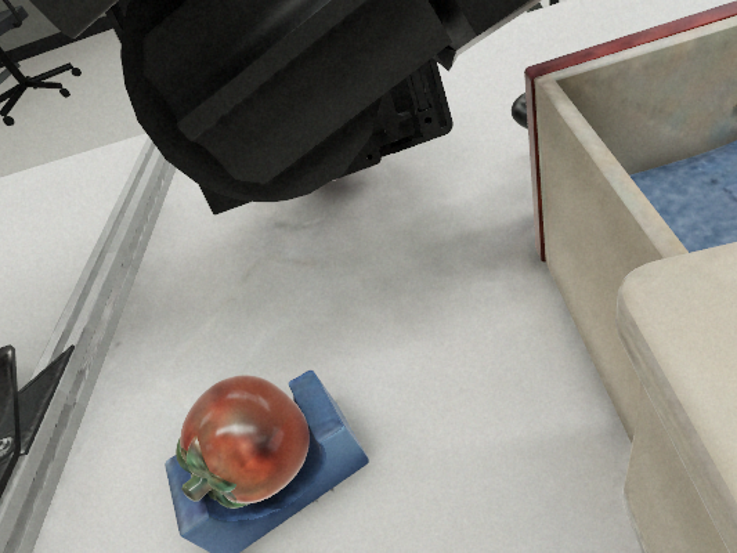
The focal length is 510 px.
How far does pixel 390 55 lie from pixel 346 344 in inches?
5.61

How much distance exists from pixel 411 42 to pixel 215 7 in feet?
0.135

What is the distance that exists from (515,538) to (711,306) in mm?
112

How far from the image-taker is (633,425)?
0.154 metres

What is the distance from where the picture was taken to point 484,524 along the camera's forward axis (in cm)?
16.0

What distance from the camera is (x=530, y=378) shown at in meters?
0.190

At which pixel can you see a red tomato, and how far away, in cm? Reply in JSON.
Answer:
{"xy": [259, 430], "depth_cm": 15.2}

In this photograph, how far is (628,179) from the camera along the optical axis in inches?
4.75

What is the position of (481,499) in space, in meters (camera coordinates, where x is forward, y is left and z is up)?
(0.166, -0.037, -0.074)

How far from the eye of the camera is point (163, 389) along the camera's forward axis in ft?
0.800

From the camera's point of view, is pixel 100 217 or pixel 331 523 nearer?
pixel 331 523

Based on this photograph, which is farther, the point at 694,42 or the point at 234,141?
the point at 694,42

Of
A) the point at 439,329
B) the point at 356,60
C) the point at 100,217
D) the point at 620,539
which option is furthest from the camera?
the point at 100,217

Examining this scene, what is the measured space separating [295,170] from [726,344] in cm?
9.3

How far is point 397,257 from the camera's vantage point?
0.842 ft

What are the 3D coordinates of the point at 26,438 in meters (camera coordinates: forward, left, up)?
(0.217, 0.144, -0.068)

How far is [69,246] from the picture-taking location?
14.47 inches

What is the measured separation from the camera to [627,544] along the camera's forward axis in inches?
5.71
